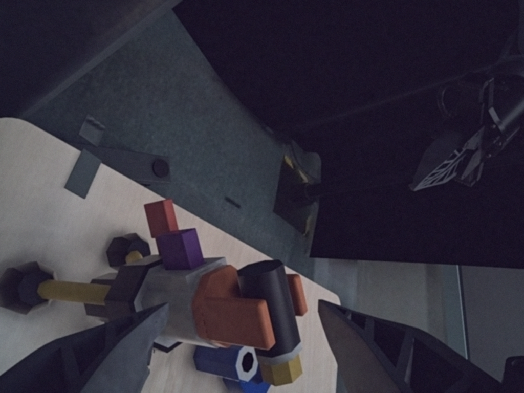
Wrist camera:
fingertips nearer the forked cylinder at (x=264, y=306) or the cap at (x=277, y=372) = forked cylinder
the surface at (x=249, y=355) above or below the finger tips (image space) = below
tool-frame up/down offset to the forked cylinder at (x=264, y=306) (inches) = down 0.6
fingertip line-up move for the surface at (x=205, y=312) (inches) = left 0.8; down 1.0
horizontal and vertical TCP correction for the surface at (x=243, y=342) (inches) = left 0.0; down 1.3
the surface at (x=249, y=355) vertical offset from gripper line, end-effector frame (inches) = down 6.3
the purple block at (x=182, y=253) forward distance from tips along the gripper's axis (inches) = 2.9
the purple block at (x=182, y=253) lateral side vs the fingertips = left
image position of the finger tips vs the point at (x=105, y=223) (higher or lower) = lower
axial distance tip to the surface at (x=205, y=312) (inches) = 1.8
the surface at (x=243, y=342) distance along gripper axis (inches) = 1.2
